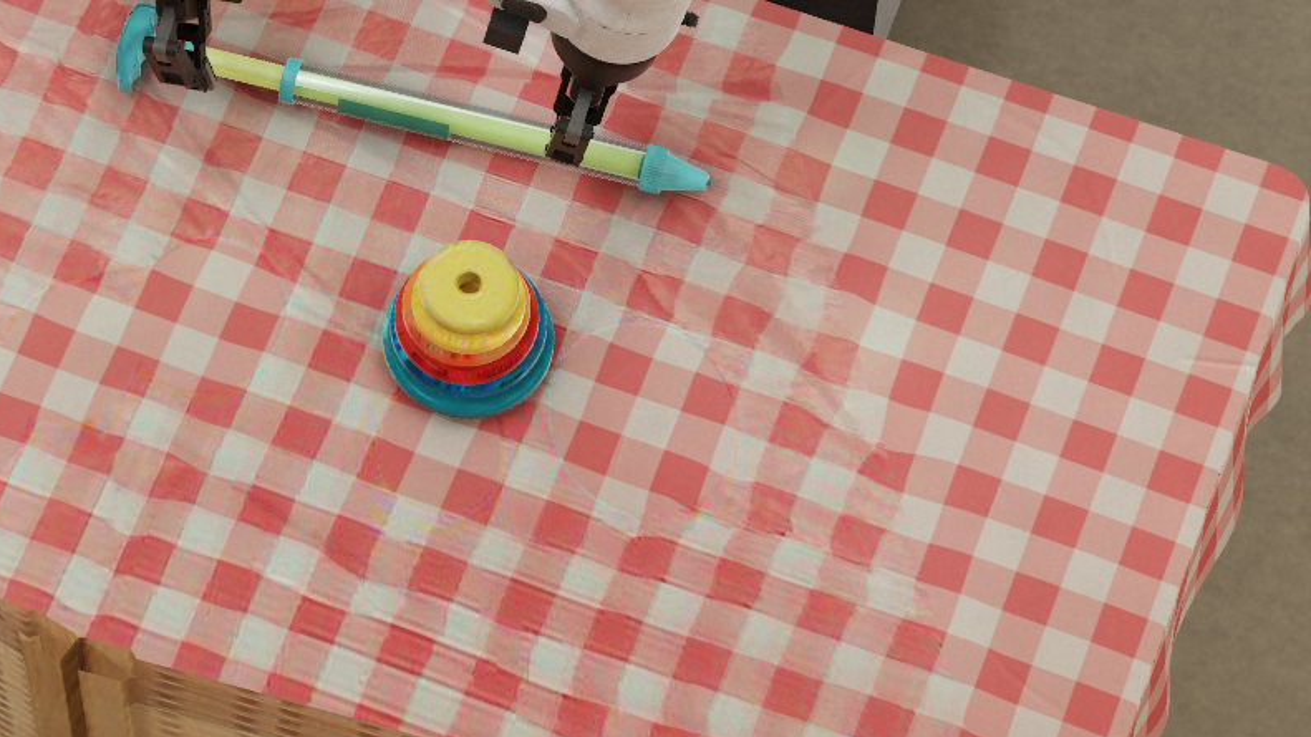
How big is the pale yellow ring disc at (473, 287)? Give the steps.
Actual size: about 6.9 cm
Edge pixels: (419, 287), (520, 287)
Size in pixels = 520 - 419 = 101 px
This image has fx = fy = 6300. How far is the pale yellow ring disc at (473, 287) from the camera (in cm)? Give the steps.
Distance = focal length * actual size / size in pixels = 6300 * 6.9 / 101 = 430.4 cm
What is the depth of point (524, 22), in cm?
417.6
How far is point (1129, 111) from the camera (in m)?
5.231
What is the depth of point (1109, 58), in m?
5.250
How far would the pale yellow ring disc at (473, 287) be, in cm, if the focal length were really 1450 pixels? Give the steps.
Distance = focal length * actual size / size in pixels = 1450 * 6.9 / 101 = 99.1 cm
